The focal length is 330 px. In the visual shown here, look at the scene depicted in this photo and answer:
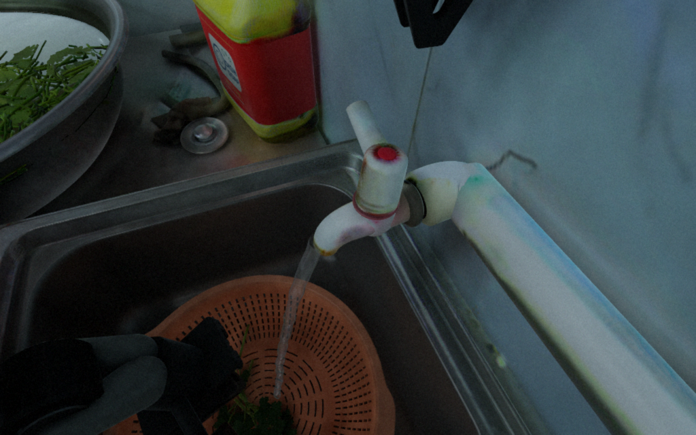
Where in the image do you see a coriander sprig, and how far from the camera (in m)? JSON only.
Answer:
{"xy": [244, 427], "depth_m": 0.369}

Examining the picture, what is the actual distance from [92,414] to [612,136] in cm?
34.6

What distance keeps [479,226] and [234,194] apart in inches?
12.72

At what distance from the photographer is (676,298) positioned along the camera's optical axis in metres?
0.149

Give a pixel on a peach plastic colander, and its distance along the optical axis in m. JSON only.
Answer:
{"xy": [242, 287], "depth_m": 0.444}

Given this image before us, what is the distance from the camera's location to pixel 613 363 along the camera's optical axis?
0.485 feet

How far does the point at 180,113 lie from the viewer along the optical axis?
2.057 ft

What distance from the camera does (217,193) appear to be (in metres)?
0.423

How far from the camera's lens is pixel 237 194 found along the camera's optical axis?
43.1 cm

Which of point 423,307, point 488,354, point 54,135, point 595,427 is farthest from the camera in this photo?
point 54,135

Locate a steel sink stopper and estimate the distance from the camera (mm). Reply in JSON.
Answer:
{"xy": [211, 130], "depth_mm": 611}

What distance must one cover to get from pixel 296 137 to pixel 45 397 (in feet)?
1.671

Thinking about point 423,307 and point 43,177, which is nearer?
point 423,307

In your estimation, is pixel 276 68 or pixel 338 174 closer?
pixel 338 174

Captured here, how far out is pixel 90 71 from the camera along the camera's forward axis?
54.7 centimetres

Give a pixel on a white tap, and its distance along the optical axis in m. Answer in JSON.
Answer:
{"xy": [381, 188], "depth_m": 0.181}

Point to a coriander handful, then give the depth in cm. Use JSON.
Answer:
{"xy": [15, 89], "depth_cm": 51.1}

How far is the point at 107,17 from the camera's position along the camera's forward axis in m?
0.575

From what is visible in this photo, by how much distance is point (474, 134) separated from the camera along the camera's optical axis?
24.3cm

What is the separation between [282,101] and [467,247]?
399mm

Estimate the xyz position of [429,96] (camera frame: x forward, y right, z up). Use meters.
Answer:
(0.281, 0.069, 0.102)

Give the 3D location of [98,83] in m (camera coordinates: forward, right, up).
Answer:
(0.442, -0.330, 0.177)

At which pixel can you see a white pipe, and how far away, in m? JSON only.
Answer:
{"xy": [633, 397], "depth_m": 0.141}
